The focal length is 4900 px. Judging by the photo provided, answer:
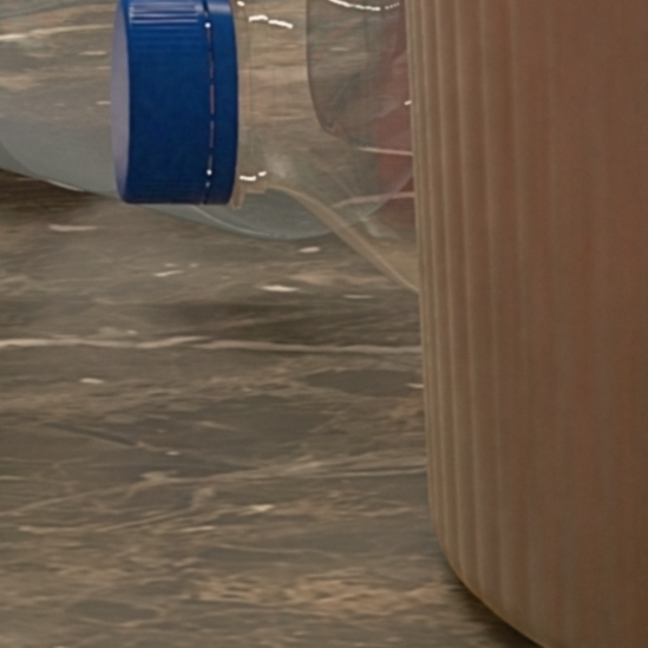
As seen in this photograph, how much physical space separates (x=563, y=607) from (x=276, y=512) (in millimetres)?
80

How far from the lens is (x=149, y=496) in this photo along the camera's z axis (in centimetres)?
62.5

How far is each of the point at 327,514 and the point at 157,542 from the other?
0.026m

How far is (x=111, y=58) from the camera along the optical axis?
0.742 meters

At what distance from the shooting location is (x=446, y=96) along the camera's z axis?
0.556 m

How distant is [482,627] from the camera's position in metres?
0.570

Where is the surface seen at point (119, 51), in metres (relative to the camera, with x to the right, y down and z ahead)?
(-0.030, -0.041, 0.729)

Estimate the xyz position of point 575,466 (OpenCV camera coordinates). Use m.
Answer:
(0.027, 0.016, 0.537)

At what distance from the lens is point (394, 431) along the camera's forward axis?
66.0cm

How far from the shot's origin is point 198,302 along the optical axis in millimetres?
735

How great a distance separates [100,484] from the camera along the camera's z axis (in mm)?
630

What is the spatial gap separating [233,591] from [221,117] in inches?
5.80

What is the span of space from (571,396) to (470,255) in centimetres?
2.7

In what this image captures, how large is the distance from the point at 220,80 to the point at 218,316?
3.6cm

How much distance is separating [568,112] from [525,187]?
1.4 centimetres

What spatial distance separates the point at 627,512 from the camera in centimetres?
53.0

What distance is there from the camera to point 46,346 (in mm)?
706

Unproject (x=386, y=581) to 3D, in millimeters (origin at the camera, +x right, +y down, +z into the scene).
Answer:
(7, 31, 588)
